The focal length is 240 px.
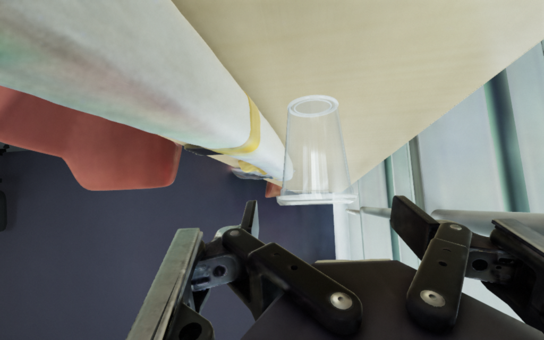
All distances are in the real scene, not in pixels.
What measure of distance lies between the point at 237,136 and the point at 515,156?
65.9 centimetres

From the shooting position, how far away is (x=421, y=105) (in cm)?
31.6

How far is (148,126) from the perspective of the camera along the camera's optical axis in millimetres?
134

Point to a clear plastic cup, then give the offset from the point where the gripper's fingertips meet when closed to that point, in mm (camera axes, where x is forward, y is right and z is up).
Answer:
[308, 124], offset (104, 7, 74)

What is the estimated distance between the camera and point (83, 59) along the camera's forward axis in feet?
0.23

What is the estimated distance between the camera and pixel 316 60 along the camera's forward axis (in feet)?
0.70

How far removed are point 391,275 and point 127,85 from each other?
0.12 metres

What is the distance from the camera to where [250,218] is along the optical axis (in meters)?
0.13

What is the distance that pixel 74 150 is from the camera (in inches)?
41.53

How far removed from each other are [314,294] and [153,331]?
0.04m

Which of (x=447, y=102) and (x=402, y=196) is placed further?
(x=447, y=102)

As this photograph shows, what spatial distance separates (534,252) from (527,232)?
1.1 cm

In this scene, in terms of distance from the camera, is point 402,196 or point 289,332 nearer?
point 289,332

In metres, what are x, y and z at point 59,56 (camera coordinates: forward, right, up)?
(0.067, -0.059, 0.031)

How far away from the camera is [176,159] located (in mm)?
987

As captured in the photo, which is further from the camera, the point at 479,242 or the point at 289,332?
the point at 479,242

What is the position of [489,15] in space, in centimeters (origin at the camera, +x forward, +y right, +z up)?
(16.6, 14.8, 10.6)

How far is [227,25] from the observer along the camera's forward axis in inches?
6.76
